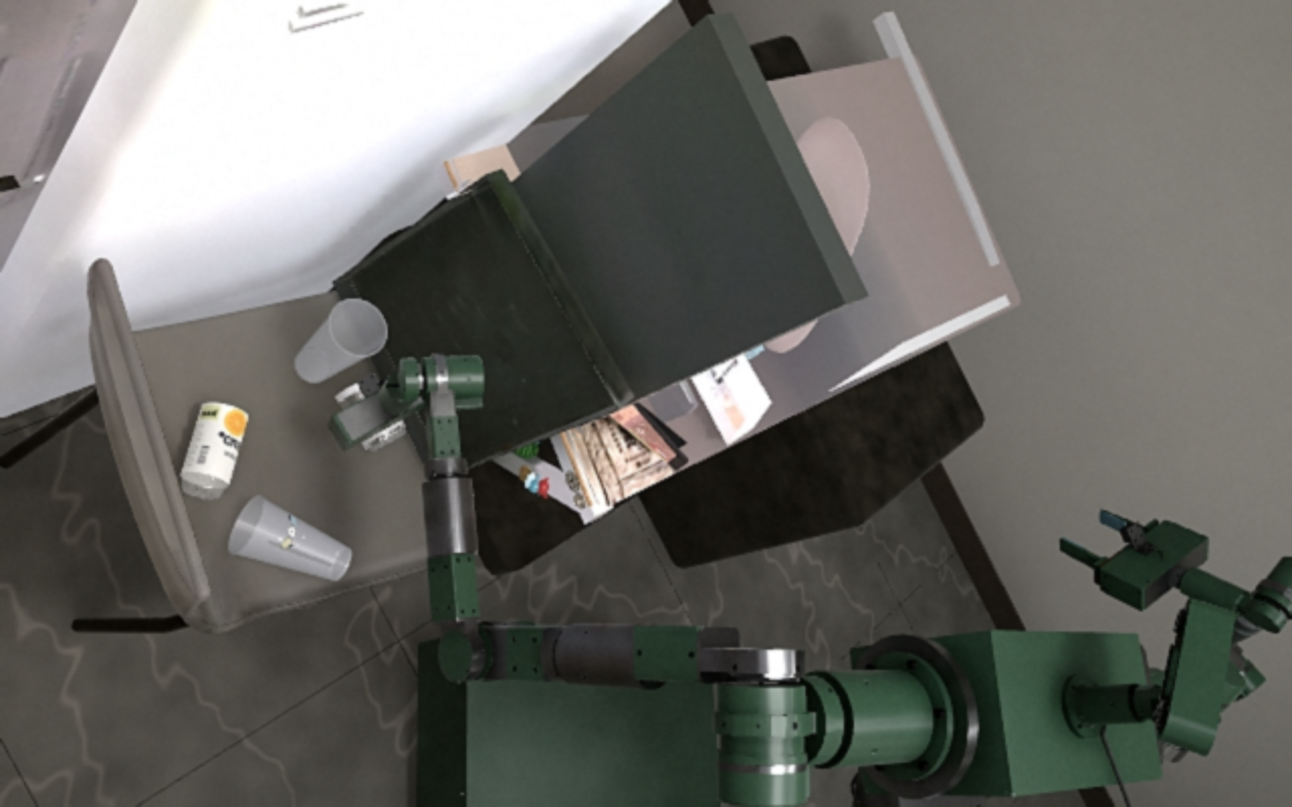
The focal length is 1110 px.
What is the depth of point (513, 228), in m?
1.415
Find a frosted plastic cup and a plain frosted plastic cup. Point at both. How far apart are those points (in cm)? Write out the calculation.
Frosted plastic cup: pixel (273, 533), depth ~ 143.4 cm
Plain frosted plastic cup: pixel (338, 337), depth ~ 157.7 cm
Offset across the image ~ 26.5 cm
Depth offset = 157.7 - 143.4 = 14.3 cm
Straight-line distance = sqrt(offset across the image**2 + depth offset**2) = sqrt(26.5**2 + 14.3**2) = 30.1 cm
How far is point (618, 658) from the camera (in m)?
1.138
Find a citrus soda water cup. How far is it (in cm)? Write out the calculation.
Pixel: (227, 434)
Edge pixels: (199, 498), (228, 404)
Size in pixels = sqrt((228 - 199)**2 + (498 - 404)**2) = 98 px
True size ~ 12.8 cm
Distance = focal length * true size / size in pixels = 1110 * 12.8 / 98 = 145.0 cm
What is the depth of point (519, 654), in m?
1.247
